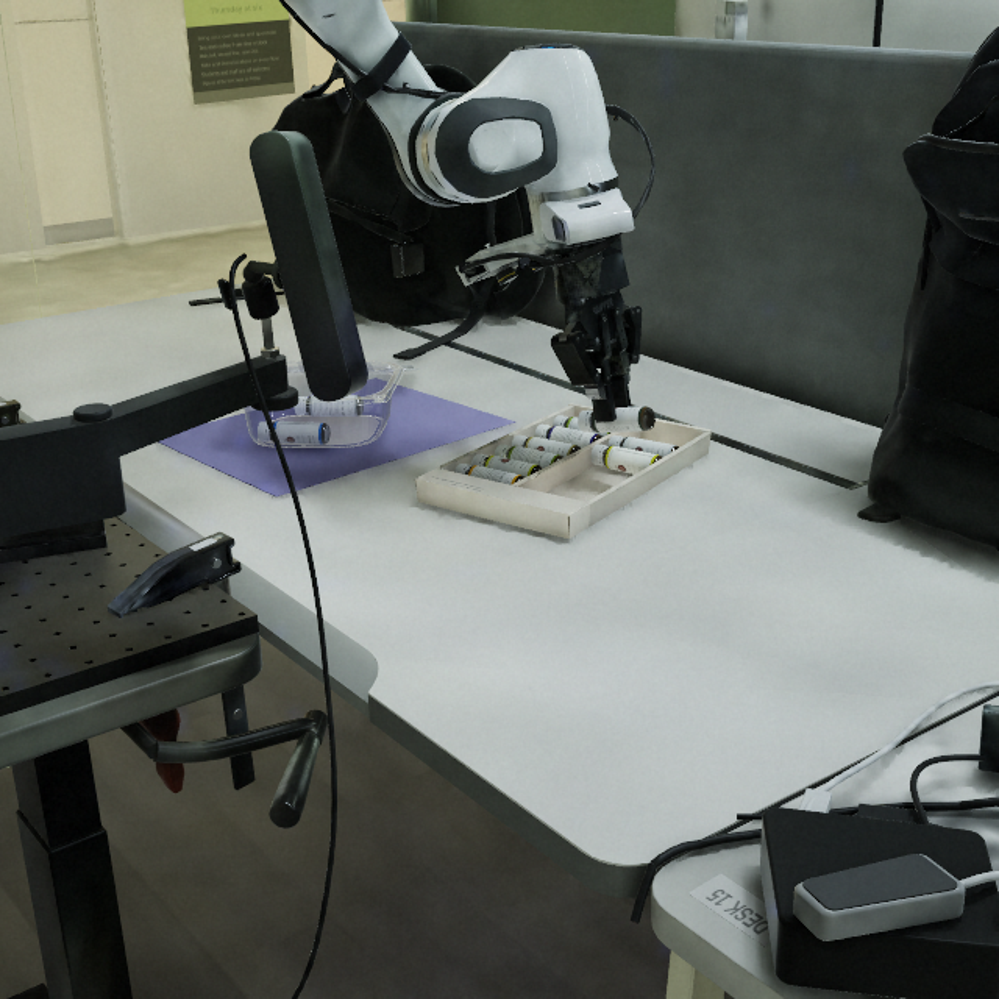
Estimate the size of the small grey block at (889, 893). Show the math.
Actual size ~ 8.8 cm
Opposite edges: (793, 911), (959, 881)
Size in pixels = sqrt((959 - 793)**2 + (911 - 881)**2) = 169 px
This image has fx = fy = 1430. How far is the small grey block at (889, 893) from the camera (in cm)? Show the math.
Depth = focal length * actual size / size in pixels = 1430 * 8.8 / 169 = 74.5 cm
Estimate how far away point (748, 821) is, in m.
0.915
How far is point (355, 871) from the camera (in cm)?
205.5
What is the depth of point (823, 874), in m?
0.788
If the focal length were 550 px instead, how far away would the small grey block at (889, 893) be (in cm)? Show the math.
Depth = focal length * actual size / size in pixels = 550 * 8.8 / 169 = 28.6 cm
